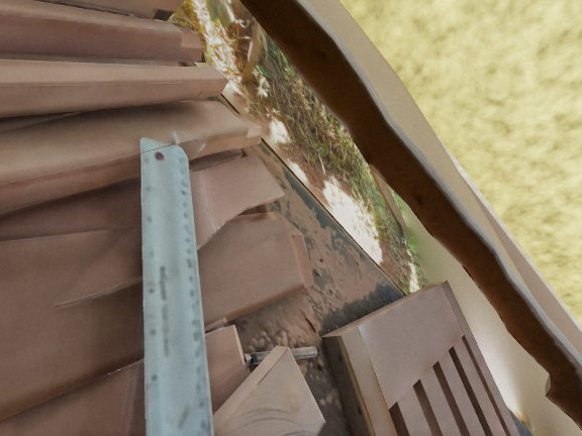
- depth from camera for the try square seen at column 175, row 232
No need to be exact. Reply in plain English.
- As far as I can tell, the try square seen at column 175, row 232 is 20 centimetres from the camera.
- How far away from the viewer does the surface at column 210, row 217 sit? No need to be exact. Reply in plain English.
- Along the camera's viewing axis, the surface at column 210, row 217 is 24 centimetres out.
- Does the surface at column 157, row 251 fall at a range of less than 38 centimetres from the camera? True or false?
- True
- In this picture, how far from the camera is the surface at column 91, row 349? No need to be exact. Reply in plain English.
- From where the picture was taken, the surface at column 91, row 349 is about 16 centimetres away.
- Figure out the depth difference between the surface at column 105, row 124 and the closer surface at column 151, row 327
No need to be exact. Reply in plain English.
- The camera's distance to the surface at column 105, row 124 is greater than its distance to the surface at column 151, row 327 by 5 centimetres.
